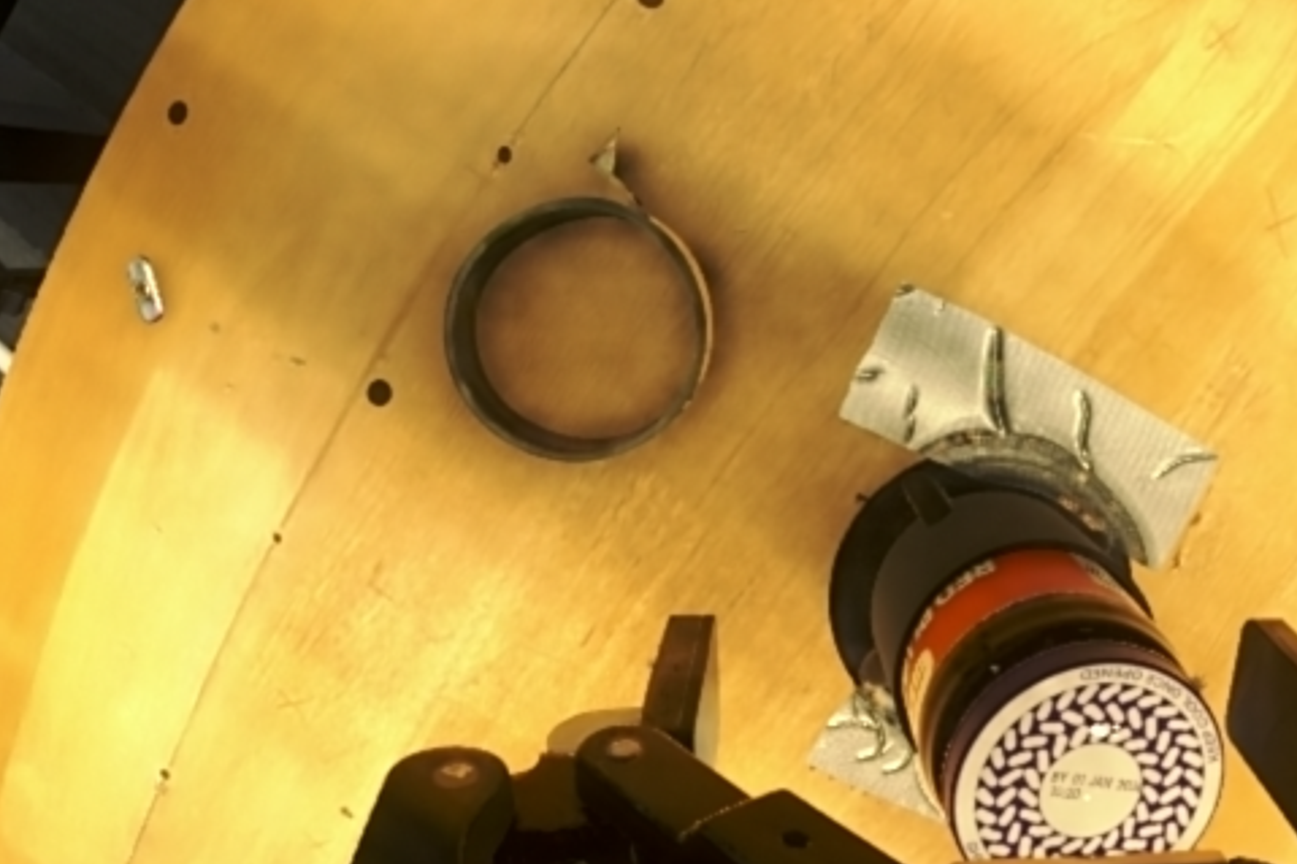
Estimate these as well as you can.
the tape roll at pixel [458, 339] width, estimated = 8.3 cm
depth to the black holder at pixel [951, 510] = 31.4 cm
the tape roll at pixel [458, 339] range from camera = 30.7 cm
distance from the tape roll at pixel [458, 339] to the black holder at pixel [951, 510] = 16.3 cm
